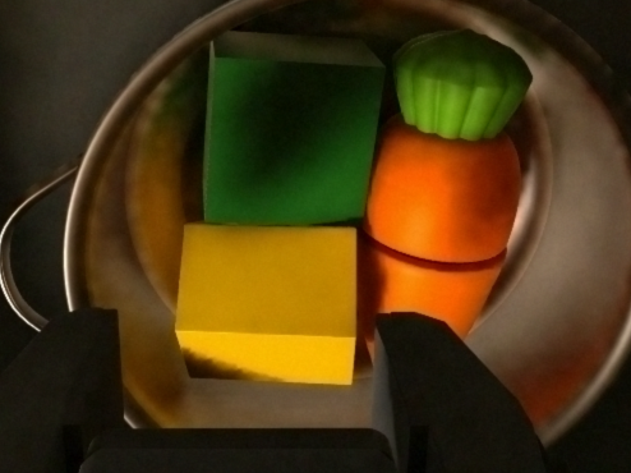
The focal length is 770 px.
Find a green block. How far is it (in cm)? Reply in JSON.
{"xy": [270, 95], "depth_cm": 16.3}
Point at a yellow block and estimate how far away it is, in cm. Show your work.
Pixel: (304, 312)
Edge pixels: (177, 298), (356, 306)
Size in pixels = sqrt((356 - 177)^2 + (306 - 298)^2) = 179 px
Actual size ≈ 4.0 cm
Distance = focal length * actual size / size in pixels = 770 * 4.0 / 179 = 17.2 cm
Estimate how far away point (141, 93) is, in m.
0.14
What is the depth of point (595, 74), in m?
0.14
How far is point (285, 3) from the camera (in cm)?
13.8
